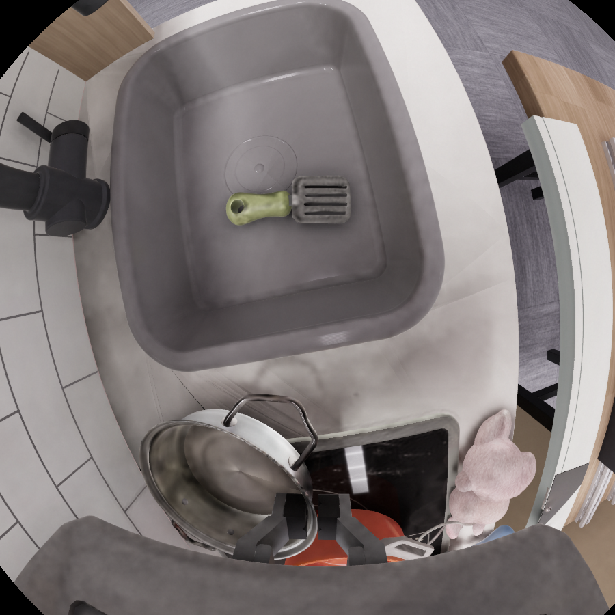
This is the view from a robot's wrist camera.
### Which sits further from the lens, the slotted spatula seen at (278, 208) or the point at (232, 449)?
the slotted spatula seen at (278, 208)

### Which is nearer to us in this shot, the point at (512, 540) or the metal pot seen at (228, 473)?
the point at (512, 540)

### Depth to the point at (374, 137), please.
0.145 m

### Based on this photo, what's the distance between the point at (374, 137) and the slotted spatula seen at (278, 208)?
0.076 m

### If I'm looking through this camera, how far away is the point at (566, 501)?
0.159 m

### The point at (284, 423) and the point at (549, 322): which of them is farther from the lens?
the point at (549, 322)

